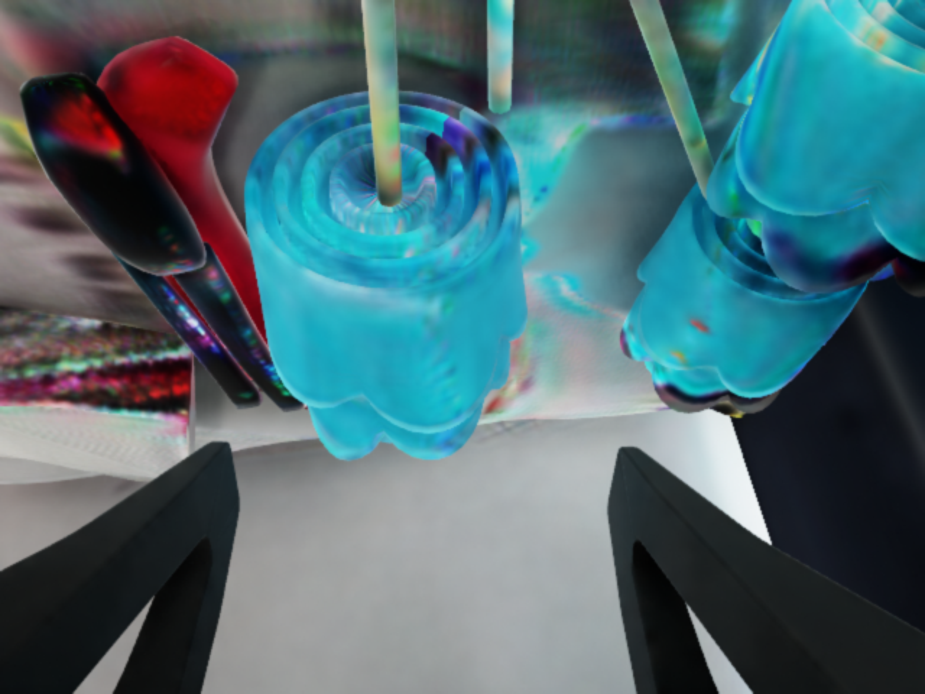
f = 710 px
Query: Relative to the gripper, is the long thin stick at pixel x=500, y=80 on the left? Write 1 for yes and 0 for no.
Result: 0
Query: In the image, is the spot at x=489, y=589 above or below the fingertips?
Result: below
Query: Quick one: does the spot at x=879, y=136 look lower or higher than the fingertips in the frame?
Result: higher
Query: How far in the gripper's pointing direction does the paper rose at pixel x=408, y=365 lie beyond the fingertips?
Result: 1.2 cm
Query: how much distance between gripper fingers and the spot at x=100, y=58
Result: 9.0 cm
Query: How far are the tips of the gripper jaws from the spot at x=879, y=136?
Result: 8.6 cm
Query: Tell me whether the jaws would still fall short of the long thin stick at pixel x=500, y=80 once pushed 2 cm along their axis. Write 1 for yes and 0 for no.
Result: 1
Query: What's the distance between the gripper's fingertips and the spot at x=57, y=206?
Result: 10.3 cm
